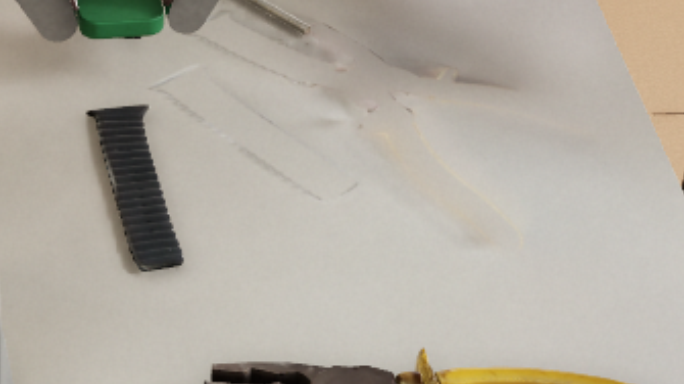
From the viewpoint of this photo, the point at (535, 107) is 101 cm away.
The estimated depth of the point at (246, 123) from the camera is 97 cm.
Looking through the camera, the point at (576, 223) is about 93 cm away.
Weighing the point at (664, 92) against the point at (276, 225) for camera distance, the nearer is the point at (276, 225).
The distance of the point at (576, 223) from the long black watch strap at (121, 129) is about 25 cm.
From the lens, the long black watch strap at (121, 129) is about 95 cm away.
